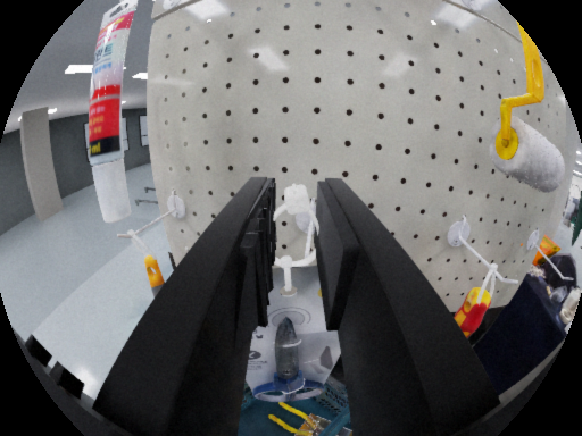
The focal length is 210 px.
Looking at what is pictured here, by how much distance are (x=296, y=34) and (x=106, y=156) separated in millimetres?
195

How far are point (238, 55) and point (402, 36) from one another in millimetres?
159

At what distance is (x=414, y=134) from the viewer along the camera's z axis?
6.15 inches

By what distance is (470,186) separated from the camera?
16.0 cm

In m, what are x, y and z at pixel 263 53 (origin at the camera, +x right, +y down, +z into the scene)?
(-0.026, -0.154, 0.151)

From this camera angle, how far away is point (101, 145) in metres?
0.108

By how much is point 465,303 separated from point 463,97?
0.200m

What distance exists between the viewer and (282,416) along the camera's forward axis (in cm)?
27.9

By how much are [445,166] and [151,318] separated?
0.749 ft

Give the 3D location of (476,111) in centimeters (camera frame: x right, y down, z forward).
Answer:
(18.7, -10.7, 12.8)

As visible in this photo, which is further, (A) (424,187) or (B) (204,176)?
(B) (204,176)

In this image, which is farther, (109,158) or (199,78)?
(199,78)

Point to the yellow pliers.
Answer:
(309,427)

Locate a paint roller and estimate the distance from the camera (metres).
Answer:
(512, 156), 0.074 metres

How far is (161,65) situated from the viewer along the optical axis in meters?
0.166

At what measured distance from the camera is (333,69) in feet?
0.484

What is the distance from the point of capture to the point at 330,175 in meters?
0.189

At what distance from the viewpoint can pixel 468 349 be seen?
0.014m

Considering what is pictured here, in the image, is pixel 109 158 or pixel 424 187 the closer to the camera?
pixel 109 158
